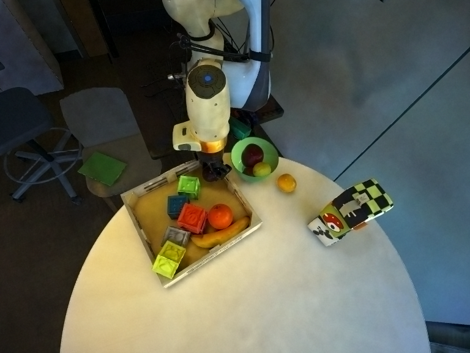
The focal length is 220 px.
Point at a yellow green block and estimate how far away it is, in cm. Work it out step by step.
Position in the image: (164, 266)
Edge pixels: (158, 254), (179, 264)
Size in the image = sqrt((179 - 158)**2 + (264 - 254)**2) = 23 px
True size ~ 5.3 cm
Depth = focal length * true size / size in the image = 220 * 5.3 / 23 = 50.7 cm
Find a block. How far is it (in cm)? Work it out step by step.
Position in the image: (371, 198)
Edge pixels: (341, 216), (383, 189)
Size in the image = sqrt((383 - 341)**2 + (216 - 189)**2) = 50 px
True size ~ 10.9 cm
Depth = focal length * true size / size in the image = 220 * 10.9 / 50 = 48.0 cm
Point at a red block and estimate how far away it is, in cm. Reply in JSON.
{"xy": [194, 222], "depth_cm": 55.0}
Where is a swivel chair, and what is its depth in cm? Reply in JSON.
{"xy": [31, 112], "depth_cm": 134.2}
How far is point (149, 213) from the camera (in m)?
0.656
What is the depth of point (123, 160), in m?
1.460
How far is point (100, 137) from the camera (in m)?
1.473
